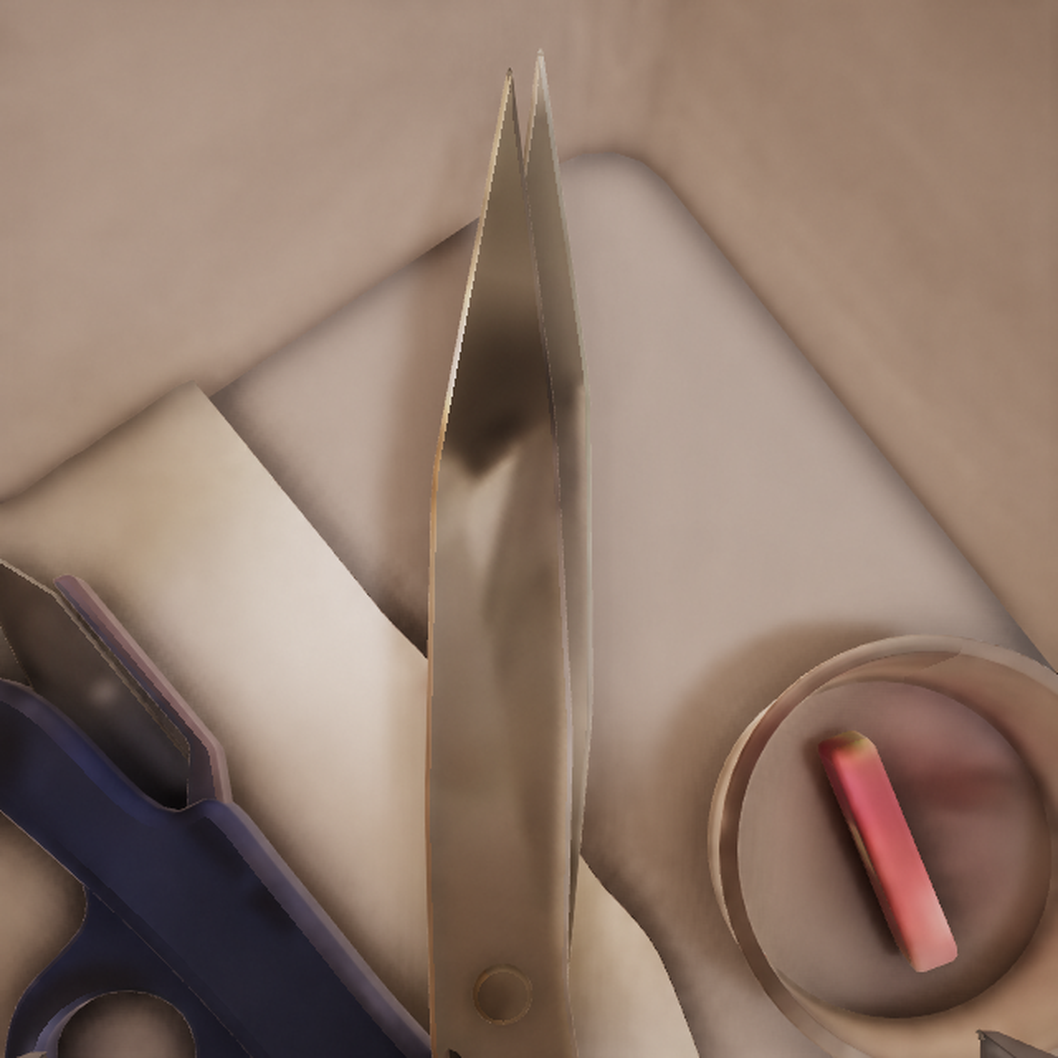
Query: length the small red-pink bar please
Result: 3.7 cm
